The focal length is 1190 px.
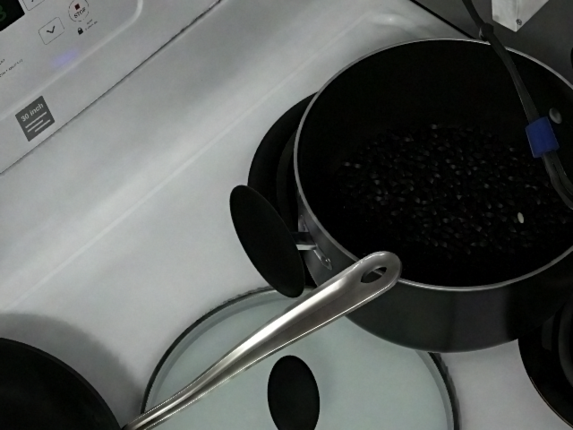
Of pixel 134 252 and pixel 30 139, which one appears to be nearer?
pixel 30 139

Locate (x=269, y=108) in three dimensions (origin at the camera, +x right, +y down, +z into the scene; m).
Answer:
(-0.014, -0.092, 1.035)

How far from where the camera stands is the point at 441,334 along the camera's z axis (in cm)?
84.1

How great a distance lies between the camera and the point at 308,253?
0.884 metres

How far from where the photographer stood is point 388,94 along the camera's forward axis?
0.954m

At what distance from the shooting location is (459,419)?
865mm

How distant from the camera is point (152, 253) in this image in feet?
3.148

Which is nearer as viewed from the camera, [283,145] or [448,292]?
[448,292]

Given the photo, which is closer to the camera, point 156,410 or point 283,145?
point 156,410

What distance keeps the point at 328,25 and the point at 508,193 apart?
9.76 inches

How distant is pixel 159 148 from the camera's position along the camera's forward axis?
39.32 inches

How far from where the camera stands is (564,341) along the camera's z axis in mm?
884

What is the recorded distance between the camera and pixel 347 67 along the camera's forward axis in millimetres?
900

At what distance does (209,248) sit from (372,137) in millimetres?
164

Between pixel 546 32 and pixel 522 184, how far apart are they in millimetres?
189

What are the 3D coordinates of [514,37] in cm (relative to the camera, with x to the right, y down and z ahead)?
(20.4, -15.9, 106.5)

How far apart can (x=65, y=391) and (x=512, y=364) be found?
32.9 centimetres
